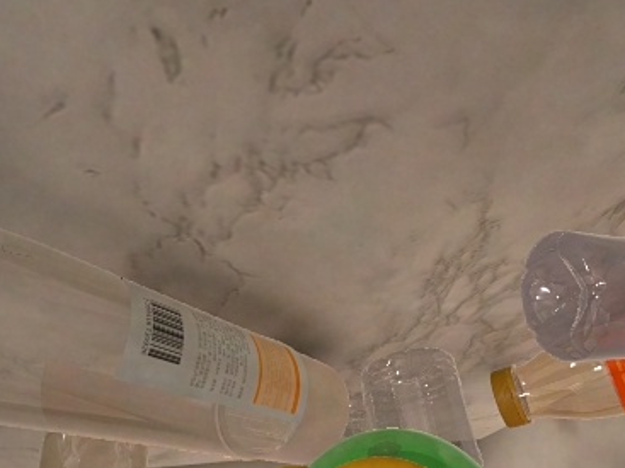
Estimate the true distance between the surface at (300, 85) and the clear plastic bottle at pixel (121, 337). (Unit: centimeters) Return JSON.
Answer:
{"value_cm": 9.8}
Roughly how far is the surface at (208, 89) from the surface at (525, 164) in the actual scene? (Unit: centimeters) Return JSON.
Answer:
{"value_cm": 11.0}
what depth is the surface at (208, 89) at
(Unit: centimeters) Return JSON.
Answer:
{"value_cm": 14.5}
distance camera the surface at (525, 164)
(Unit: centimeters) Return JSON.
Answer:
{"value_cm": 18.2}
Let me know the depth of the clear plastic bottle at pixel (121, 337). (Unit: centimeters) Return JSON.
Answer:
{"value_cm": 17.6}
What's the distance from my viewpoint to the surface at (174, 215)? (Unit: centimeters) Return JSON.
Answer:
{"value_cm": 18.6}
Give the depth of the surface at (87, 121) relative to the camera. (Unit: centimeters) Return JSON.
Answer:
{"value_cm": 15.1}
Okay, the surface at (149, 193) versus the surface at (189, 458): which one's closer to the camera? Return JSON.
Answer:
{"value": "surface at (149, 193)"}
